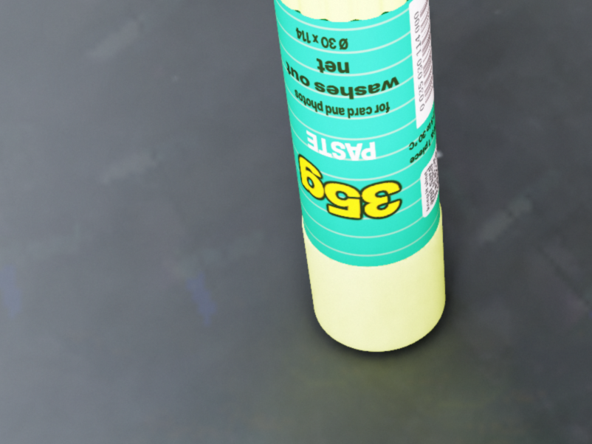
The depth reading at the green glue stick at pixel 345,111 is 36.4 centimetres.
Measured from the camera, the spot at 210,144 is 47.0 centimetres away.
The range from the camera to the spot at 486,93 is 47.3 centimetres.
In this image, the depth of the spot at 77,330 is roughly 43.2 centimetres.
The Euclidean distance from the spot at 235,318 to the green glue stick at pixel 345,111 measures 8.3 centimetres.
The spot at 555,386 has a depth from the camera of 40.8 centimetres.
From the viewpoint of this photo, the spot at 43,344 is 43.0 centimetres away.
